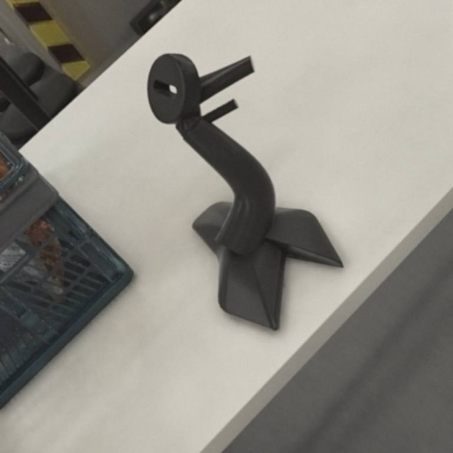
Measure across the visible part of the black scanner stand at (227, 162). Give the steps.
Real size ≈ 21.0 cm
Opposite edges: (179, 53), (283, 288)
Size in the image = sqrt((283 - 179)^2 + (288 - 53)^2) = 257 px
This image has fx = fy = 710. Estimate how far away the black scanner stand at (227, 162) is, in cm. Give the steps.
Distance from the camera = focal length * real size / size in the image = 710 * 21.0 / 257 = 58.0 cm
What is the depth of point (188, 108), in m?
0.57
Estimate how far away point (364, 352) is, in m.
1.36
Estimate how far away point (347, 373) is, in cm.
135.1
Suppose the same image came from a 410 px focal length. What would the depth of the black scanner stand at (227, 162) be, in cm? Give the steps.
Distance from the camera = focal length * real size / size in the image = 410 * 21.0 / 257 = 33.5 cm
